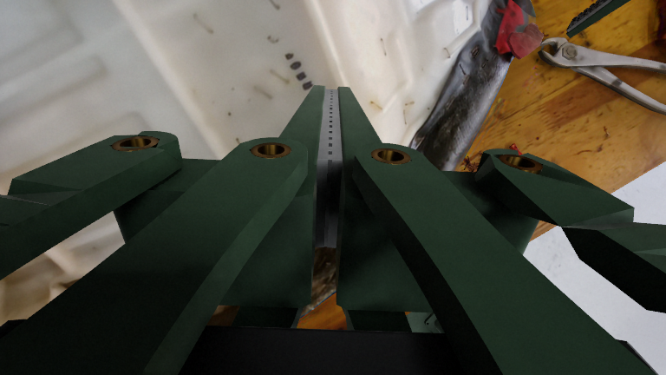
**how much left or right till im lined up with the silver pliers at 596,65**
Probably 10.2 in right.

**Let me know the depth of the silver pliers.**
11.4 in or so.

**What left-right and up-down translation of the end effector aligns it with point 206,131, leaving depth alone?**
Move the gripper 2.3 in left and 0.5 in down.

**Does the end effector need a leftward or rightward shift to align with point 605,77?**
Hmm, right.

**Say the move that gets the fingers lined up with point 104,32.**
Roughly 3.6 in left and 1.2 in up.

**How far must I push the gripper forward so the fingertips line up with point 104,32?**
0.7 in in the pointing direction.

